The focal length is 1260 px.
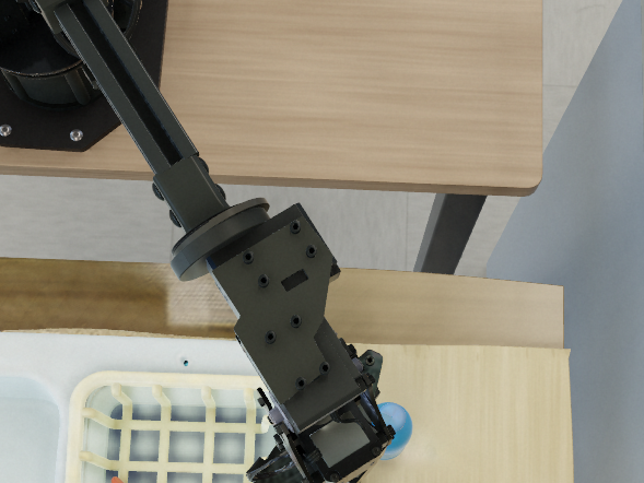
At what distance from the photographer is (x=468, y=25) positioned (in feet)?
3.10

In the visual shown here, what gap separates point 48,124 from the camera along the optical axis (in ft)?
3.01

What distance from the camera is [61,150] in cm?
91.6

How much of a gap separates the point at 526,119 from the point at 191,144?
0.44 m

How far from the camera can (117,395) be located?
76.0 centimetres

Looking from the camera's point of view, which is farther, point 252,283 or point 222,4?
point 222,4

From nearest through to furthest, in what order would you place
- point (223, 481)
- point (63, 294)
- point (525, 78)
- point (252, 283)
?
point (252, 283) < point (223, 481) < point (63, 294) < point (525, 78)

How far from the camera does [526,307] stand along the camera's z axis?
0.88m

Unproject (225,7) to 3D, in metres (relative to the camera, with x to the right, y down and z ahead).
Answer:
(-0.070, -0.173, 0.949)

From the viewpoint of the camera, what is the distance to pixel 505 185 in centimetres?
91.3

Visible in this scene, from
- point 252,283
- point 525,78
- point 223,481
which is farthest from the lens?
point 525,78

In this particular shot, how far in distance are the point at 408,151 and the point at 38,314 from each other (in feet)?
0.93

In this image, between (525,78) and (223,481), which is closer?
(223,481)

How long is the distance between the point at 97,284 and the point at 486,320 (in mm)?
270

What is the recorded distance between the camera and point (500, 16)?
94.8 centimetres

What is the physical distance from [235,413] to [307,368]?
305mm

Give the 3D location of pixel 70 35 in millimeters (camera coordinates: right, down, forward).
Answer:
(-107, -88, 552)

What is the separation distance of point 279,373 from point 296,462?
0.06m

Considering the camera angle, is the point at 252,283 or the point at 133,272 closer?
the point at 252,283

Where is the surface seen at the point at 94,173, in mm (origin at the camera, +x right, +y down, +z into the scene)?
(-163, -49, 922)

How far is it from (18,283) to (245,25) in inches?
9.86

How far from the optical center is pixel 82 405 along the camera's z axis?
0.76m

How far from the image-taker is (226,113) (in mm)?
926
